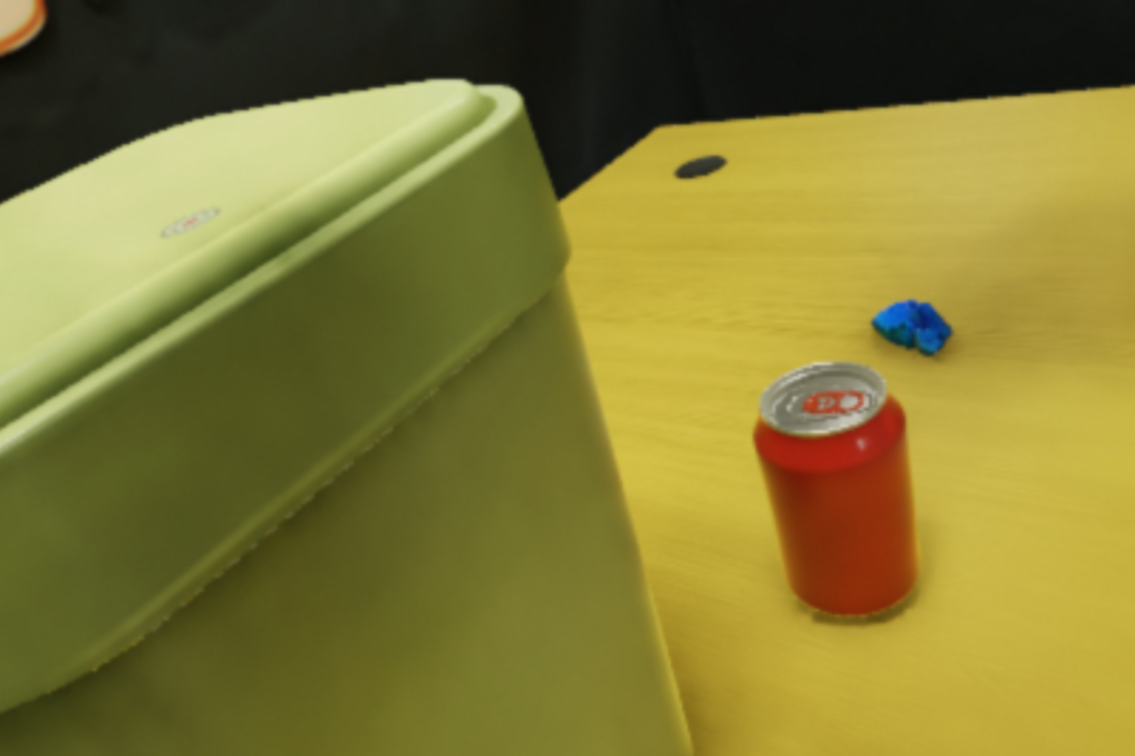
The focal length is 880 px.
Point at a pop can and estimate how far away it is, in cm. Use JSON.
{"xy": [830, 477], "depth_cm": 36.7}
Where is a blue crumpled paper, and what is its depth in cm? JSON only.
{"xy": [918, 321], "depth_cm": 57.4}
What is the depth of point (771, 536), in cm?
48.6
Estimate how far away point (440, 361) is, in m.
0.211
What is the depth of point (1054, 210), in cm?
68.0
